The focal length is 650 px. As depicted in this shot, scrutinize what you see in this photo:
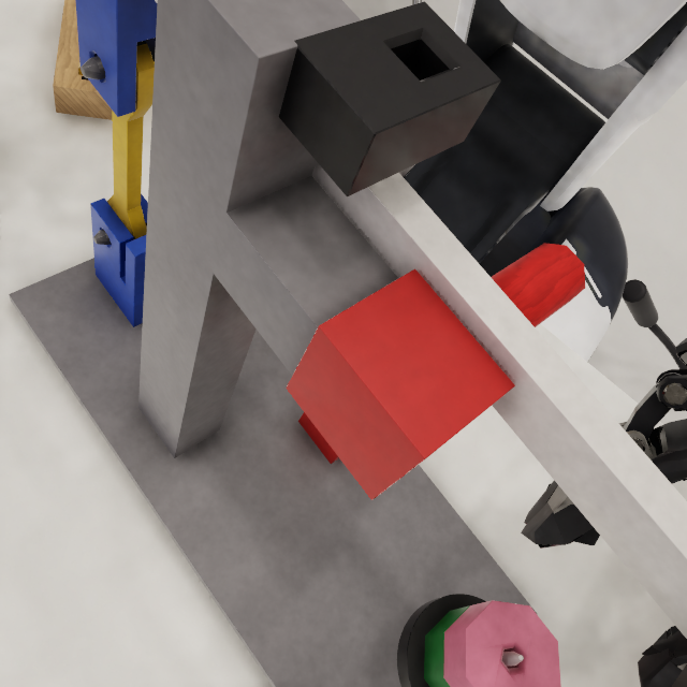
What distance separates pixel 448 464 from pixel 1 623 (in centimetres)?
25.7

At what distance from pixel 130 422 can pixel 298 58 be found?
0.266m

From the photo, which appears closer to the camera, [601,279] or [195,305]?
[195,305]

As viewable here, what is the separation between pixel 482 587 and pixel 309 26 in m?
0.324

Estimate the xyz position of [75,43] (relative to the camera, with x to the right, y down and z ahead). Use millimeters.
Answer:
(-186, -208, 452)

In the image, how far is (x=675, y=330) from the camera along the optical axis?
5.060 ft

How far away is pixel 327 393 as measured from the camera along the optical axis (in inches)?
6.65

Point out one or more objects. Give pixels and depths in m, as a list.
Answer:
- rig (283,470): 0.370 m
- green weight (432,661): 0.271 m

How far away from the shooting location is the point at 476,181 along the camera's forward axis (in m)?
0.938

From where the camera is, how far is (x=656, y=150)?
6.110ft

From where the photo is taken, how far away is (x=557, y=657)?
0.255 metres

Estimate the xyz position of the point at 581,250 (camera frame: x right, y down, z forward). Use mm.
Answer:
(374, -146, 1026)

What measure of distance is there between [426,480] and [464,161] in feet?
2.131

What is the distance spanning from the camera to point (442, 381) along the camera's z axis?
159 mm

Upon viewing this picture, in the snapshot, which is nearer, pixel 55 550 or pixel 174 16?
pixel 174 16

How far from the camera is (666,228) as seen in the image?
171.1 cm

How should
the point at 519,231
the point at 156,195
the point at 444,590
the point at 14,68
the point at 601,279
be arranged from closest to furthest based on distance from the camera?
the point at 156,195 < the point at 444,590 < the point at 14,68 < the point at 601,279 < the point at 519,231

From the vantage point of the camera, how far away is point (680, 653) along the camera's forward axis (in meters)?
0.237
